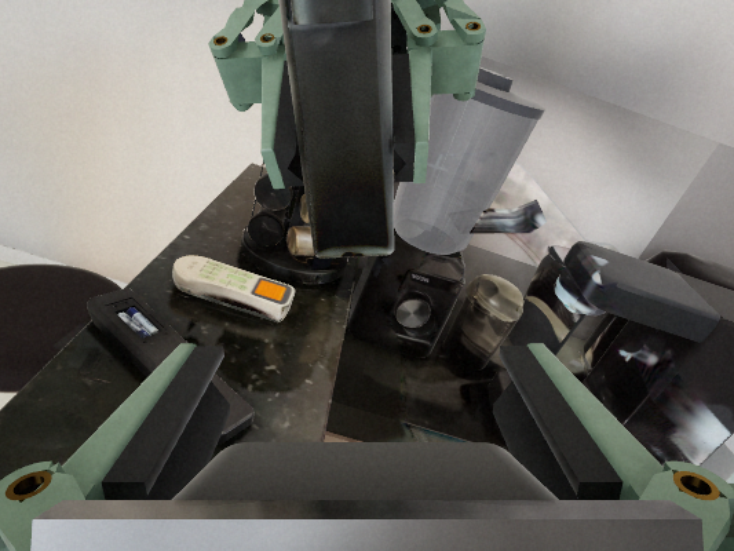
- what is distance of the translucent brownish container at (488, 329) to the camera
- Around 83.7 cm
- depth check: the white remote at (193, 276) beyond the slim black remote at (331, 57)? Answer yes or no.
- Yes
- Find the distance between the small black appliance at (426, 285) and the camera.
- Around 79.2 cm
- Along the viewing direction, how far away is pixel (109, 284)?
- Around 114.3 cm
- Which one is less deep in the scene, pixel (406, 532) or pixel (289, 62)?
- Pixel (406, 532)
